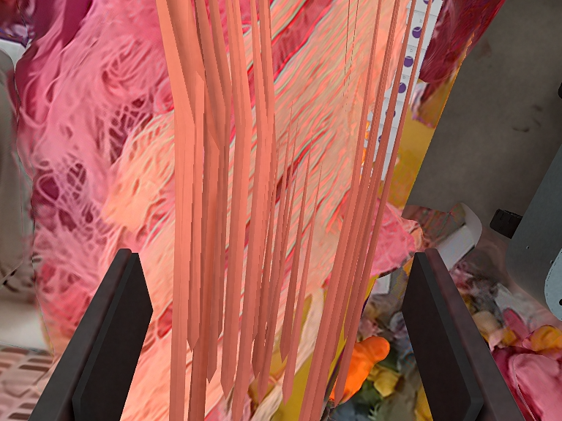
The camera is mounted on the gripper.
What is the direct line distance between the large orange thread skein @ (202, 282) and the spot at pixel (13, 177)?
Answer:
13.9 in
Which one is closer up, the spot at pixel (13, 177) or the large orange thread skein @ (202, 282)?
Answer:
the large orange thread skein @ (202, 282)
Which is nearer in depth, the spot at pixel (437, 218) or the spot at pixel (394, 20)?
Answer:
the spot at pixel (394, 20)
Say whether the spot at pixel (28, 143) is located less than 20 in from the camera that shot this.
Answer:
yes
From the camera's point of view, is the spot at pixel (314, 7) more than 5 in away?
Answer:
yes
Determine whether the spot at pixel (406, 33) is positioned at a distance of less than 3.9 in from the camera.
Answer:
no
